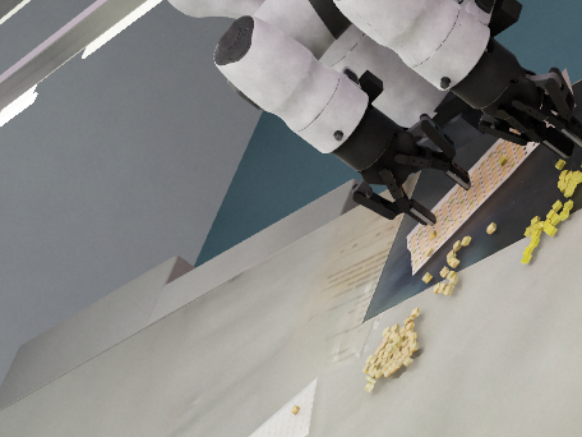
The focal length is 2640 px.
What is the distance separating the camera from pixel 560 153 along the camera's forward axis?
117.83 inches

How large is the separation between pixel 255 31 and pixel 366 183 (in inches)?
9.71

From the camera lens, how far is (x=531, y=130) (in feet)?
9.764

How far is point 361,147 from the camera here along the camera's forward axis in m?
3.128

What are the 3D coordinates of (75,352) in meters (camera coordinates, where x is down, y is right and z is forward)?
(0.228, -0.367, 4.520)

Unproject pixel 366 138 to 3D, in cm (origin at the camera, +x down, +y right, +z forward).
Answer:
(-9.4, 9.0, 312.6)

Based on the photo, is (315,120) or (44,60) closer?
(44,60)

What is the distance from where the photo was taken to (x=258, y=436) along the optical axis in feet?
10.875

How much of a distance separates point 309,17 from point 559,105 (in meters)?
0.370

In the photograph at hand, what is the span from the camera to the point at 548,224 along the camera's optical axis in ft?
9.748

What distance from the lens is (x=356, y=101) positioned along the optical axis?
3117 mm

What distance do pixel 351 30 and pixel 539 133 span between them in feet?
1.585

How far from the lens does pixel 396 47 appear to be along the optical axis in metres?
2.895

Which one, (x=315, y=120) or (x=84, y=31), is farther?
(x=315, y=120)

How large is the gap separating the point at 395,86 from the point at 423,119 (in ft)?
0.925

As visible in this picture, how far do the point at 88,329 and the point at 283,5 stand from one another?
4.892 feet

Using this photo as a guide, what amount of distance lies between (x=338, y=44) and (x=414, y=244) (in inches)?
11.94

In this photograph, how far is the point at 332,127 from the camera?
3107 mm

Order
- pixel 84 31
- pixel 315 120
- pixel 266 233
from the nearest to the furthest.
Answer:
pixel 84 31 → pixel 315 120 → pixel 266 233

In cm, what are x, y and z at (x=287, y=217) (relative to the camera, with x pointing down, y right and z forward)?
(-0.1, -0.5, 405.8)

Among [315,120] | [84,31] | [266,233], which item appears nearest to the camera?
[84,31]

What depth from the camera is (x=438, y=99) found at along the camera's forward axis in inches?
134.99

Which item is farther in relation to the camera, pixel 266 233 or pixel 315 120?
pixel 266 233
